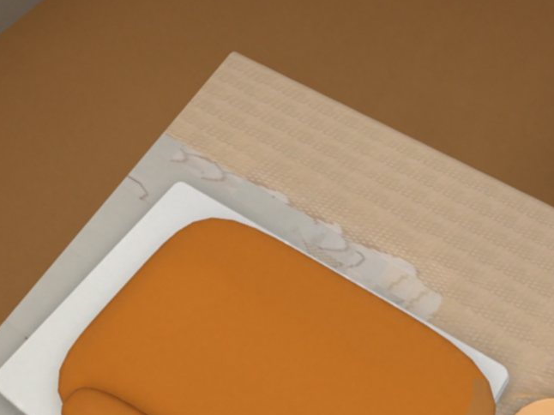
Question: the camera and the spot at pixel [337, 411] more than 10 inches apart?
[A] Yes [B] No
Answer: A

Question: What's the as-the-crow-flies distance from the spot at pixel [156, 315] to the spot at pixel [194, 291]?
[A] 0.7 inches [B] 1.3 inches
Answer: B

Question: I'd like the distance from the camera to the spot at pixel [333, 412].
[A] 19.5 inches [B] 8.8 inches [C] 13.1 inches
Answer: A

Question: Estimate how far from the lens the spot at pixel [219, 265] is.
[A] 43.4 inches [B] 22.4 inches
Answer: B

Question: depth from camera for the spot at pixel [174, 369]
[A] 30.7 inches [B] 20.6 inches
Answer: B

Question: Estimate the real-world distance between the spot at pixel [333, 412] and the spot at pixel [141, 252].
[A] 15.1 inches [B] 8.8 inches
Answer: B

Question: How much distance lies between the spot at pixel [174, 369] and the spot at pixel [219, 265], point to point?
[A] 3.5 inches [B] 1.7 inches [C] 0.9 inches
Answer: A

